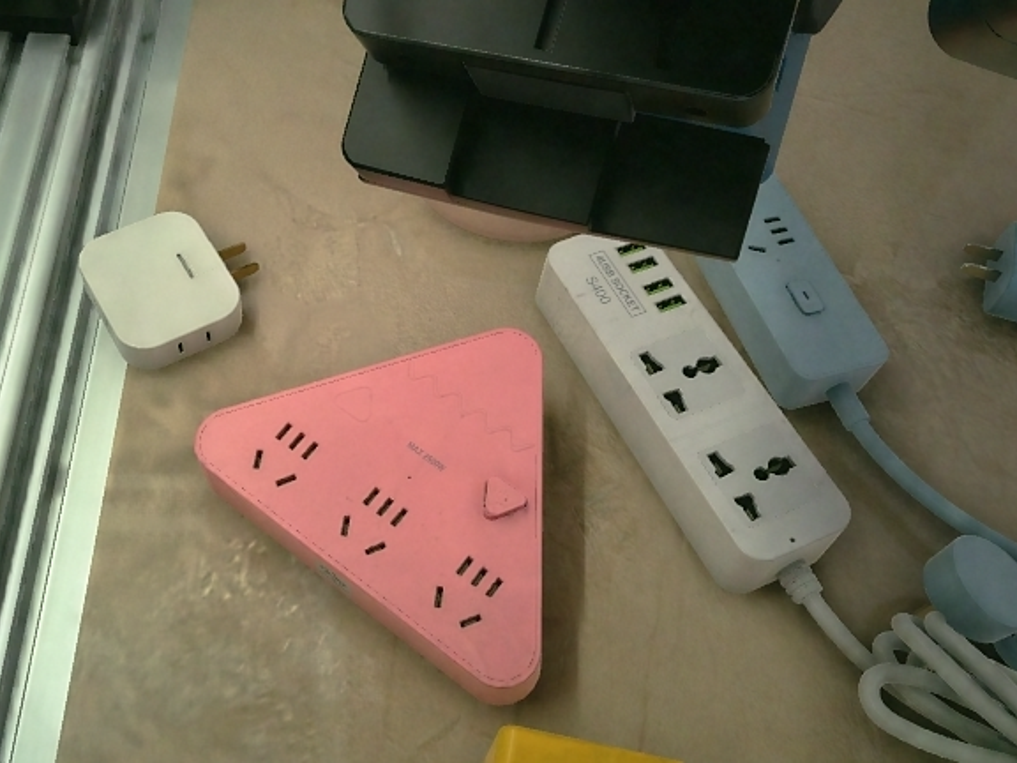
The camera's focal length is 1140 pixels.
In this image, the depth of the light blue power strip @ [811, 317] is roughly 47.5 centimeters.
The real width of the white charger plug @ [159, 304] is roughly 5.7 centimeters.
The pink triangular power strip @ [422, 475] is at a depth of 41.6 centimeters.
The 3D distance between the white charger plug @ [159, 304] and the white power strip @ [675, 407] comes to 21.4 centimeters.
